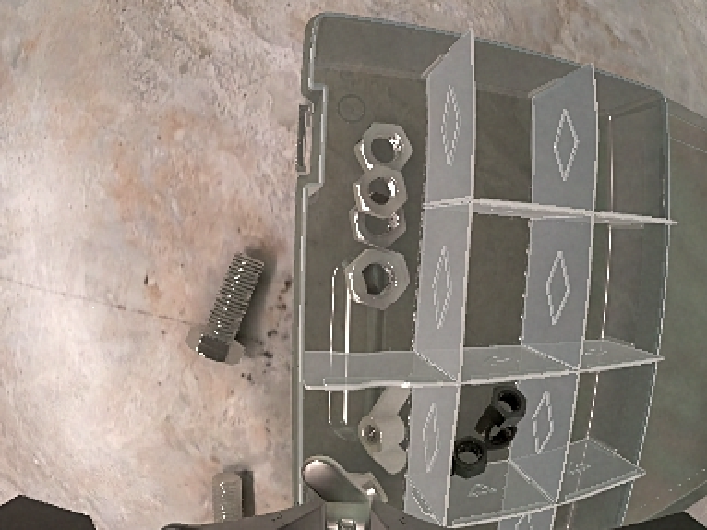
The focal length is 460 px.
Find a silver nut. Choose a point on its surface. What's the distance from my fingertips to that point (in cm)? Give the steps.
Where the fingertips would meet: at (352, 509), depth ≈ 15.8 cm
Silver nut: at (395, 133), depth ≈ 21.3 cm
Ahead = object depth − fingertip depth = 21.3 − 15.8 = 5.5 cm
Right of the fingertips ≈ 1.8 cm
Down from the fingertips ≈ -15.5 cm
Distance = √(ahead² + right² + down²) = √(5.5² + 1.8² + (-15.5)²) = 16.5 cm
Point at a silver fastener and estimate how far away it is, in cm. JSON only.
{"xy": [344, 517], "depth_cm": 14.4}
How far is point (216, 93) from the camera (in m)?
0.21
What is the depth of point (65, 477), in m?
0.19
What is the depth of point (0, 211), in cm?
18.0
